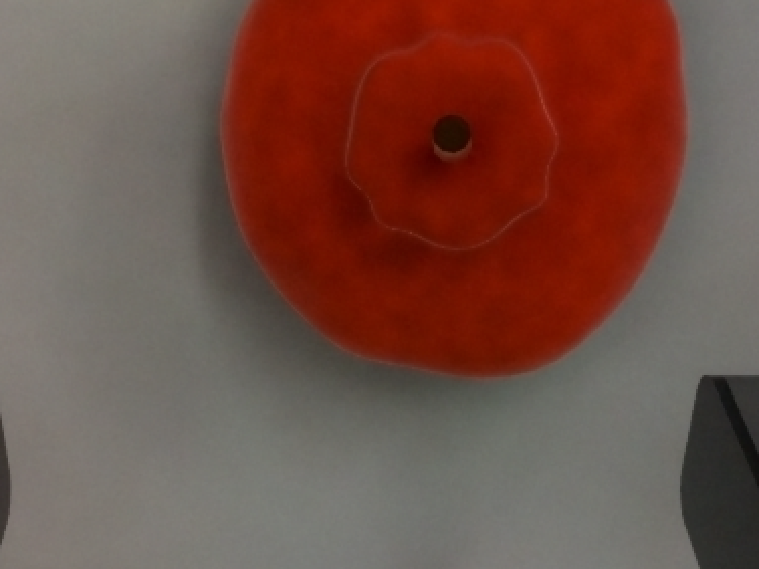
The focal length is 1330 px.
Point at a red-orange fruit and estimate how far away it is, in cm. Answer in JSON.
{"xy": [406, 194], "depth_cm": 19.2}
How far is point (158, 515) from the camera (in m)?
0.280
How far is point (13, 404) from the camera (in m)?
0.275
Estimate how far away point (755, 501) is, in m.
0.139
